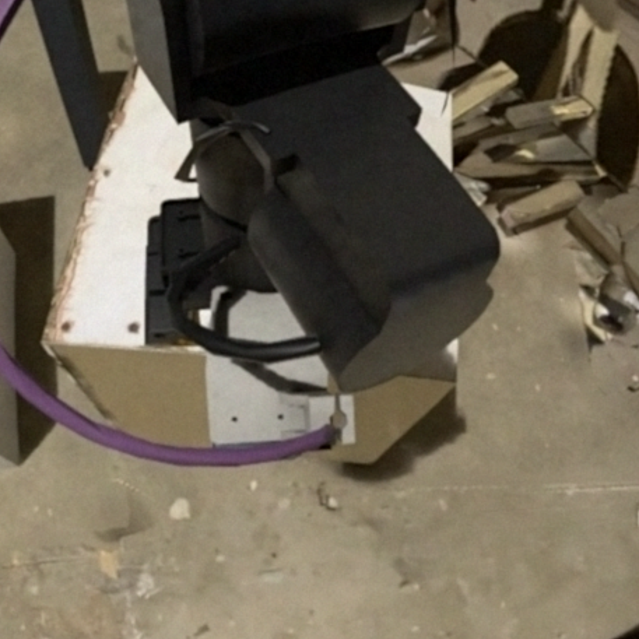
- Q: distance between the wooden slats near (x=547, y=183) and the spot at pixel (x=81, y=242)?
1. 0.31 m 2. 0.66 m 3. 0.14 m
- 2
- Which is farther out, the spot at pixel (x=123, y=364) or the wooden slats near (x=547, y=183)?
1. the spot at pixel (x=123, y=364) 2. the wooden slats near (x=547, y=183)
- 2
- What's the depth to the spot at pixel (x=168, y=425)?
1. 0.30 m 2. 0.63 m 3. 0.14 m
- 2
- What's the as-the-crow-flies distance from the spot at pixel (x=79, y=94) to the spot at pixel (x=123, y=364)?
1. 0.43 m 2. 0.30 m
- 1
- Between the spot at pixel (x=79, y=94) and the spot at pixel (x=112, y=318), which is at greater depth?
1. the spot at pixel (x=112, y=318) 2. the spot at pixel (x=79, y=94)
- 2
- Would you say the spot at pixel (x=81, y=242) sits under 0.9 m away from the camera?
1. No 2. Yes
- 2
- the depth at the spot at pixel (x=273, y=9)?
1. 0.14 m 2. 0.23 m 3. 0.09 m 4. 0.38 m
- 1
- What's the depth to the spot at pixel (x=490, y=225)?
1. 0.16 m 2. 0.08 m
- 1
